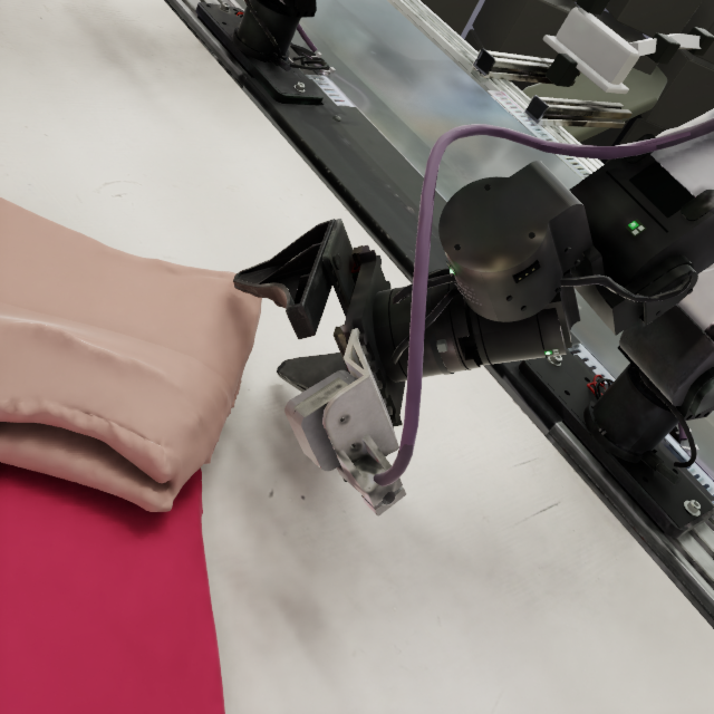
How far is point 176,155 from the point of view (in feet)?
2.62

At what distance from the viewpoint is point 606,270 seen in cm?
49.2

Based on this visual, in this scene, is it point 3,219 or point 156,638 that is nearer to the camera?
point 156,638

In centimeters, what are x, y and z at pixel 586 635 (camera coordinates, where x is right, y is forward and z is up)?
(15.4, 58.7, -18.7)

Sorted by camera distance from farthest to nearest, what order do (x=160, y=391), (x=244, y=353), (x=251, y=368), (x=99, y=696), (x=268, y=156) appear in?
(x=268, y=156) → (x=251, y=368) → (x=244, y=353) → (x=160, y=391) → (x=99, y=696)

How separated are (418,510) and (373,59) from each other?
782mm

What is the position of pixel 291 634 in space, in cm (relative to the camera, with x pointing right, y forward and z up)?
(-3.7, 49.1, -15.6)

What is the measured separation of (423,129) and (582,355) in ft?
1.28

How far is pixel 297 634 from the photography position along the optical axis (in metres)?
0.49

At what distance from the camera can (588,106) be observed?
4.535ft

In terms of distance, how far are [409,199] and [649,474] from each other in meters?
0.38

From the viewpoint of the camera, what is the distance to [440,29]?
142.1 centimetres

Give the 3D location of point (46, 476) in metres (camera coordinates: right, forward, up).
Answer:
(-0.167, 0.468, -0.064)

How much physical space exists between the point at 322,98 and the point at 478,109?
304 millimetres

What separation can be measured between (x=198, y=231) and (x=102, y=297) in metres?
0.19

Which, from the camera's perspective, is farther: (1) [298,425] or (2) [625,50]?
(2) [625,50]

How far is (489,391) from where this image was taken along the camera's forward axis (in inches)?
29.26

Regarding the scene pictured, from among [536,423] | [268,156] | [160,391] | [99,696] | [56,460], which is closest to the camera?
[99,696]

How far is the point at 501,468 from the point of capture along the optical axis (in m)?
0.68

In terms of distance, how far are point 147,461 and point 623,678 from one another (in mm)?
344

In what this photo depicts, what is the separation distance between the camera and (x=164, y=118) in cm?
83.8

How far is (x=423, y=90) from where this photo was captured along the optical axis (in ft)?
3.90

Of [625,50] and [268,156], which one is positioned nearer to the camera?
[268,156]
